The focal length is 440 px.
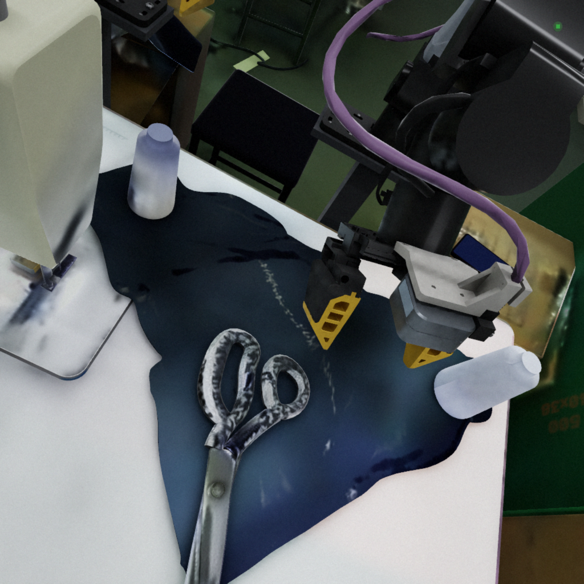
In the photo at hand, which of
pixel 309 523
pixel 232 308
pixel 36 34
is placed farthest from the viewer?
pixel 232 308

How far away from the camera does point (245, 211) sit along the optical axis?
51.8 centimetres

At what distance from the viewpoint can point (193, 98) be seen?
1.369m

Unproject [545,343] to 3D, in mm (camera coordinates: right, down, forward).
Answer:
(510, 104, 890)

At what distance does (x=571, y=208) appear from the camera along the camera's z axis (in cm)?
115.2

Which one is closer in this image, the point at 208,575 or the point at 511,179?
the point at 511,179

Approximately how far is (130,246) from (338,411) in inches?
10.47

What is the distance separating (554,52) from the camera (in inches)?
10.81

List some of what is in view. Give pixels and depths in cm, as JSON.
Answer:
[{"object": "scissors", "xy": [203, 567], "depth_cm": 33.0}]

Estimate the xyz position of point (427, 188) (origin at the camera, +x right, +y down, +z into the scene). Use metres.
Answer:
(0.090, -0.069, 0.296)

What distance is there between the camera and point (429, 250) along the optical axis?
31.5 centimetres

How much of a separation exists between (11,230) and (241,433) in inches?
9.21

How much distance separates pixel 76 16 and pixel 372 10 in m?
0.163

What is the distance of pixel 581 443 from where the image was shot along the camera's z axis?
2.610 feet

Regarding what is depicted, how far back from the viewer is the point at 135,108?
1.066m

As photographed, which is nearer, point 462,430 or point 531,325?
point 462,430

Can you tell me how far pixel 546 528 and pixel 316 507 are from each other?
0.624 metres

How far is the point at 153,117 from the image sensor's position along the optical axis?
1.213 m
